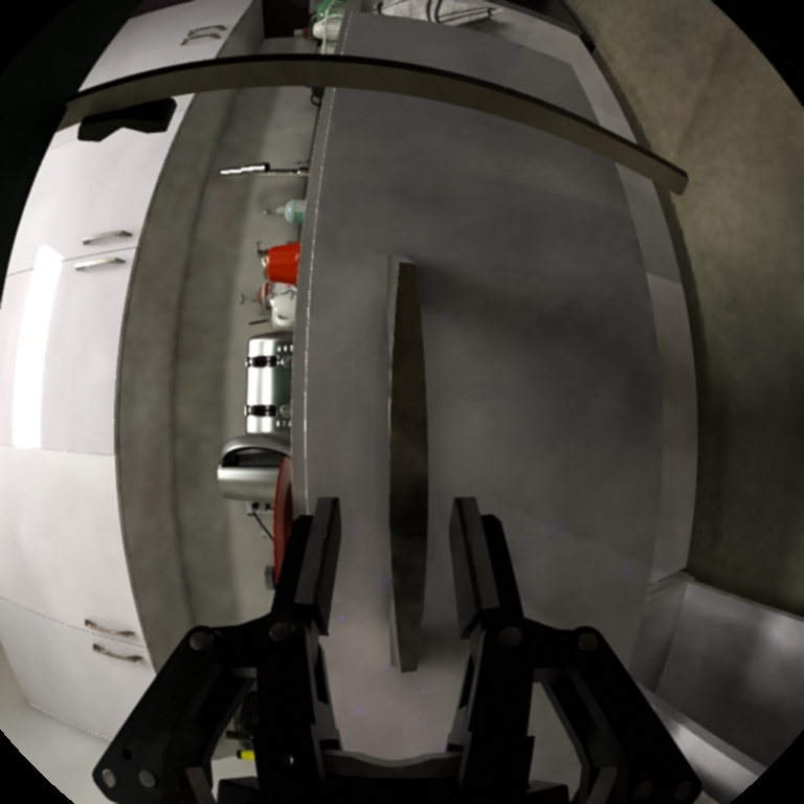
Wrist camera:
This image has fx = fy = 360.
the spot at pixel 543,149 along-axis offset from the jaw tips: 156mm
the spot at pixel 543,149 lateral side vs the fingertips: right
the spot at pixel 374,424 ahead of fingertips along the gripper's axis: 38mm
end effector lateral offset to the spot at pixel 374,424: left by 9mm
